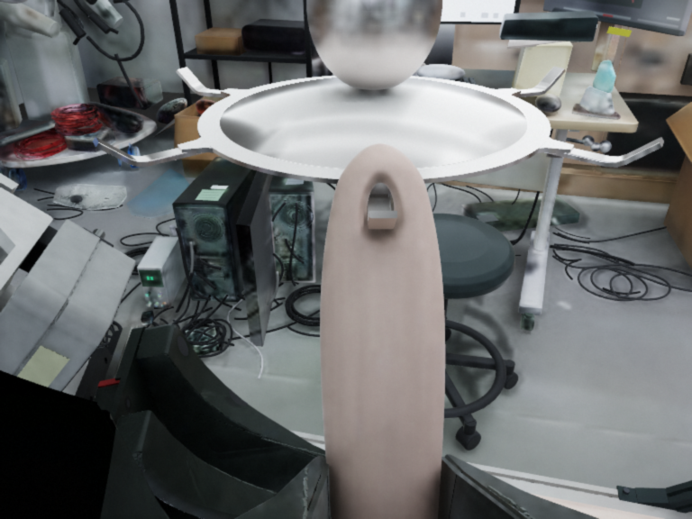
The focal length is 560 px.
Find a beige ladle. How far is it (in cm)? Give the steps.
Location: (382, 332)
Edge pixels: (320, 331), (444, 331)
Size in the image = 444 - 320 = 124 px
True size ≈ 2.3 cm
Depth = focal length × true size / size in the image = 560 × 2.3 / 124 = 10.4 cm
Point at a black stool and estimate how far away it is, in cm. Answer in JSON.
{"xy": [470, 247], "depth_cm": 123.7}
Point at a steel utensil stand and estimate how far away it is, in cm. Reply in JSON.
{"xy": [267, 118], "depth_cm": 13.3}
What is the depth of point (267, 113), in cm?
13.6
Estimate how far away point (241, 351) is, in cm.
163.1
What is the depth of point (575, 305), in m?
1.806
